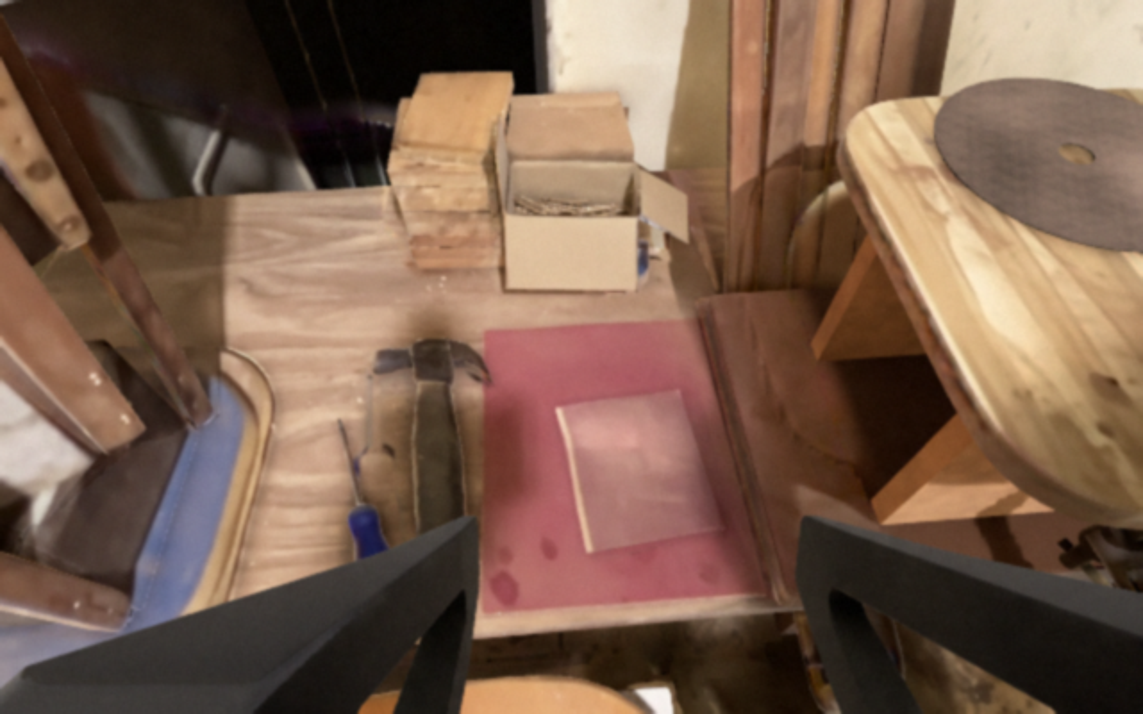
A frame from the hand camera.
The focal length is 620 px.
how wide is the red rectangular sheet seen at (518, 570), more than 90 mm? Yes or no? yes
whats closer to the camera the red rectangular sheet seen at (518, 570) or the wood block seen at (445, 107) red rectangular sheet
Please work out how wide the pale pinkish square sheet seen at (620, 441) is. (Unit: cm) 11.5
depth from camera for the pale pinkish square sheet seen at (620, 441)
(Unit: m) 0.547
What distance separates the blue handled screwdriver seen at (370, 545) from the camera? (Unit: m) 0.474
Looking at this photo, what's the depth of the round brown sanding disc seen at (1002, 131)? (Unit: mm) 423
